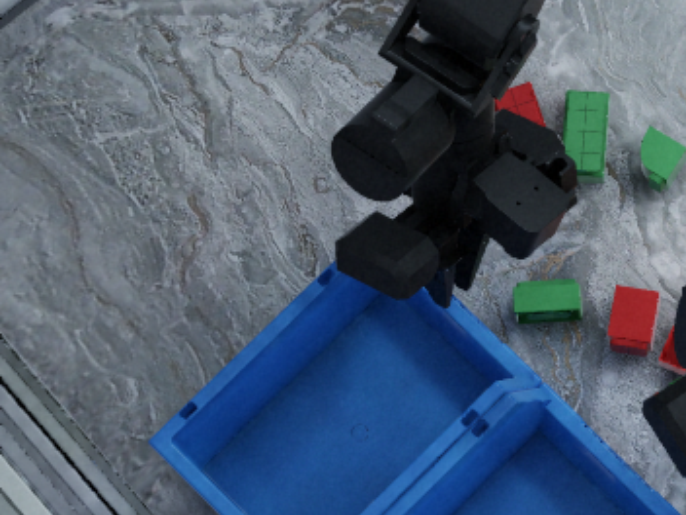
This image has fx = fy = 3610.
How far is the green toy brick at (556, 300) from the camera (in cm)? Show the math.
Real span ≈ 4.9 cm
Opposite edges: (514, 303), (582, 299)
Span in pixels = √((582 - 514)² + (303 - 299)²) = 68 px
Depth = focal length × real span / span in pixels = 3610 × 4.9 / 68 = 260.1 cm
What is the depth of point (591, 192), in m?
2.643
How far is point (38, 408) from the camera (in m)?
2.633
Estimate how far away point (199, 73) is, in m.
2.659
